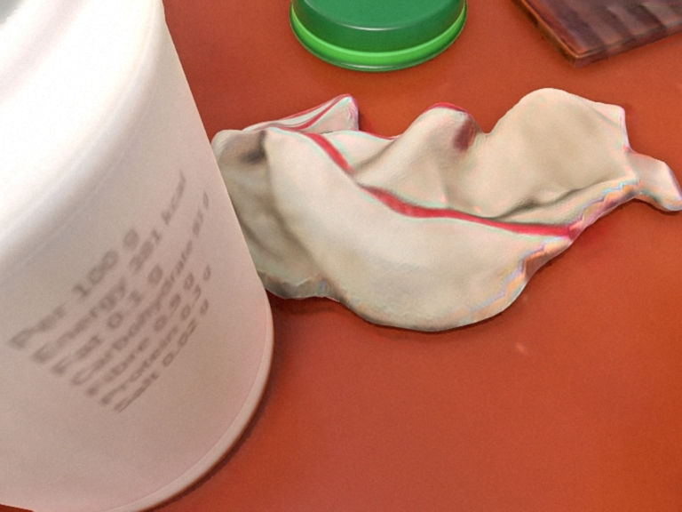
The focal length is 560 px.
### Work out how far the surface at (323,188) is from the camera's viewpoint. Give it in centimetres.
24.0

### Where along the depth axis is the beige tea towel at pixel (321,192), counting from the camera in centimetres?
23.9

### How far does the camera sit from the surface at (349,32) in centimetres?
30.4

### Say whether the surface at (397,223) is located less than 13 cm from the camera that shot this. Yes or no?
no

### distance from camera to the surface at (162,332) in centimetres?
13.0

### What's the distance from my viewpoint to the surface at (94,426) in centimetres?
13.0

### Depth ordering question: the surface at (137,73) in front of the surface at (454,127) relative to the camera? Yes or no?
yes

